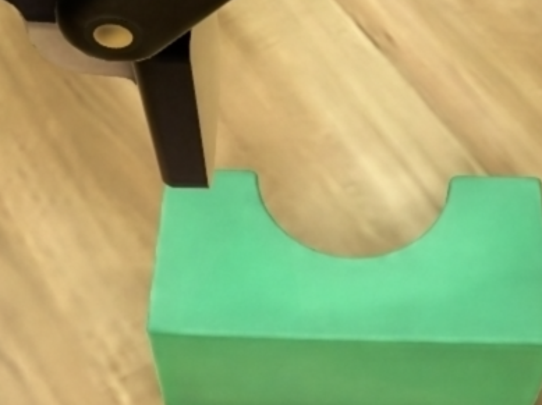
> In this wrist-cam shot, is pixel column 17, row 220 on the left or the right side of the fingers?
a. left
b. right
a. left
> How far are the gripper fingertips from the small green notched block at column 427, row 306?
a. 2 cm
b. 3 cm
b. 3 cm
> In the wrist view, how should the gripper be shifted to sit in line with pixel column 372, row 21?
a. 1 cm to the left, 9 cm up
b. 1 cm to the left, 9 cm down
a. 1 cm to the left, 9 cm up
